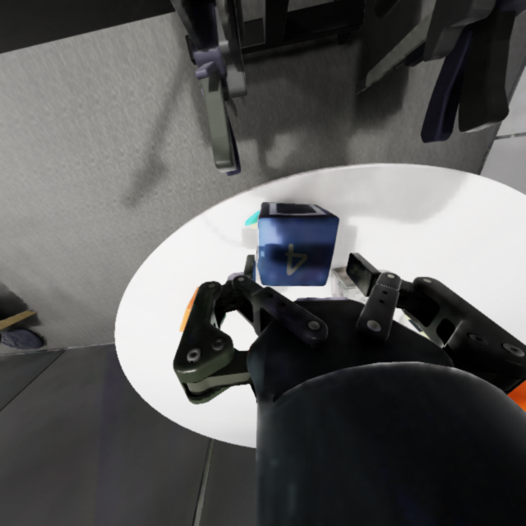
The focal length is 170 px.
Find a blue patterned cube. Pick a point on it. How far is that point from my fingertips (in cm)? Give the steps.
Where the fingertips would meet: pixel (300, 255), depth ≈ 17.1 cm
Blue patterned cube: pixel (302, 256), depth ≈ 17.5 cm
Ahead = object depth - fingertip depth = 17.5 - 17.1 = 0.4 cm
Right of the fingertips ≈ 0.5 cm
Down from the fingertips ≈ 0.0 cm
Straight-line distance = sqrt(ahead^2 + right^2 + down^2) = sqrt(0.4^2 + 0.5^2 + 0.0^2) = 0.6 cm
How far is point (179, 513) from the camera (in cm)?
66.7
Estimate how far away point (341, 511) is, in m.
0.03
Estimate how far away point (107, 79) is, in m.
0.70
